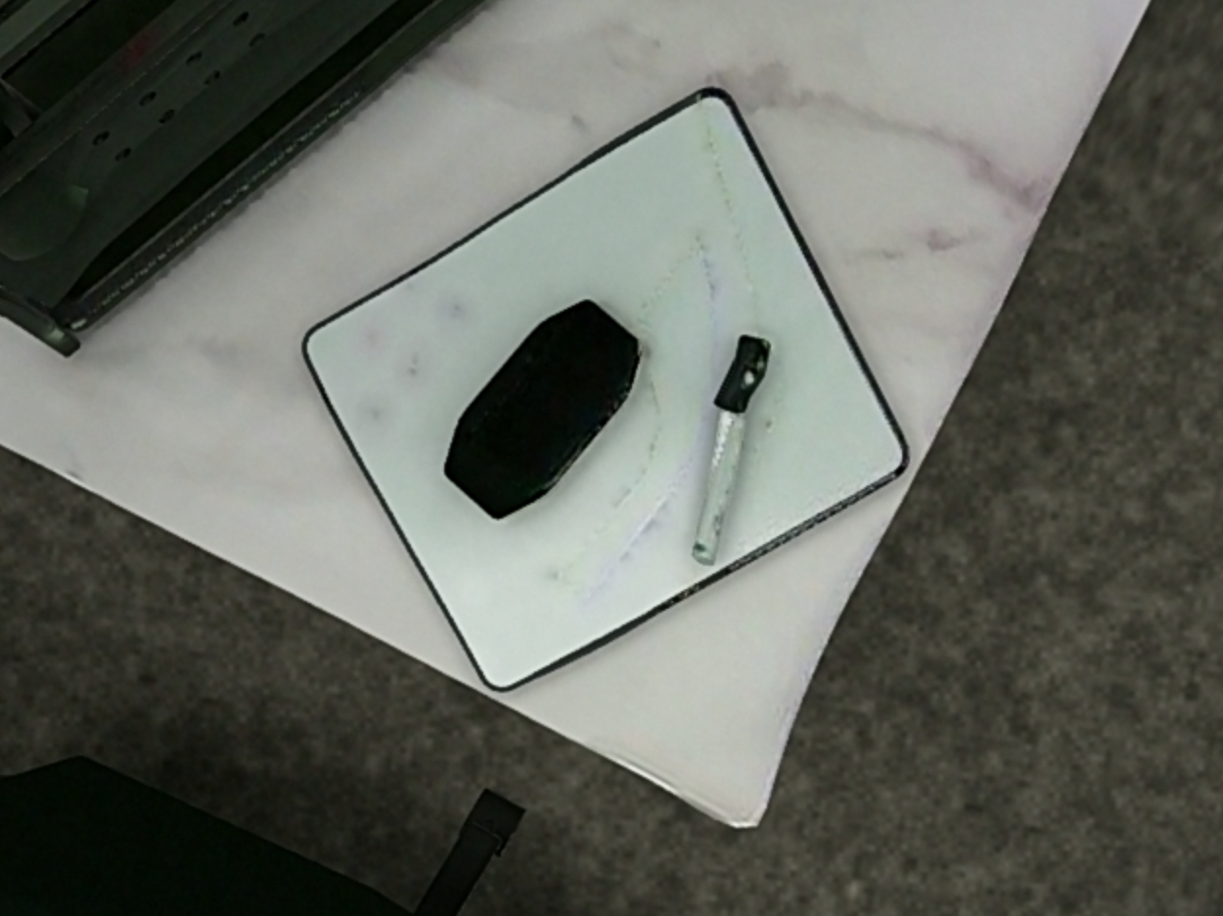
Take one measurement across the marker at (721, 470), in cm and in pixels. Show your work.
Real span ≈ 7.9 cm
Edge pixels: (705, 565), (732, 413)
Span in pixels = √((732 - 705)² + (565 - 413)²) = 154 px
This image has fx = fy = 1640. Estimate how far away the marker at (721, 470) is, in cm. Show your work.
Depth = focal length × real span / span in pixels = 1640 × 7.9 / 154 = 84.1 cm
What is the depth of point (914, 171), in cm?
85.1
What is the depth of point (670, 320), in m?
0.851
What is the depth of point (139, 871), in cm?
113.2
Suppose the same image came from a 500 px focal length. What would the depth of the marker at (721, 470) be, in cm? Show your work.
Depth = focal length × real span / span in pixels = 500 × 7.9 / 154 = 25.6 cm
